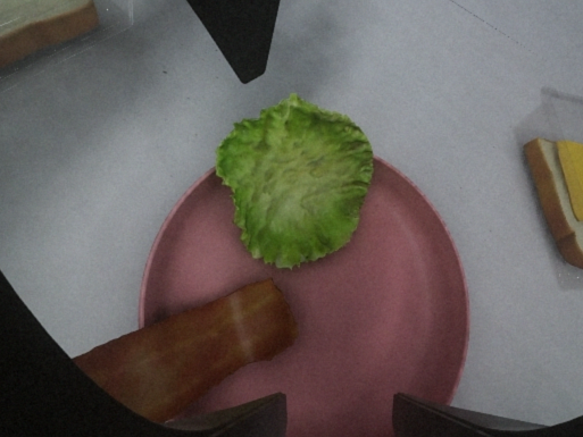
**Give the depth of the surface at (346, 253) relative to the camera. [millimeters]**
around 244 millimeters

**The green lettuce leaf @ (288, 218) vs the surface at (443, 28): is the first one nearer the camera? (Y/N)**
Y

**Would you say the brown bacon strip @ (158, 387) sits under 370 millimeters away from the camera? (Y/N)**
Y

**Judge whether the surface at (174, 213) lies more than 86 millimeters away from the camera. (Y/N)**
Y

**Tell me if the surface at (39, 225) is beyond 100 millimeters from the camera. (Y/N)**
Y

**Let me know the depth of the surface at (415, 56). [millimeters]**
around 335 millimeters

**From this vantage point, how far off is the surface at (558, 314), in millimeters?**
around 276 millimeters

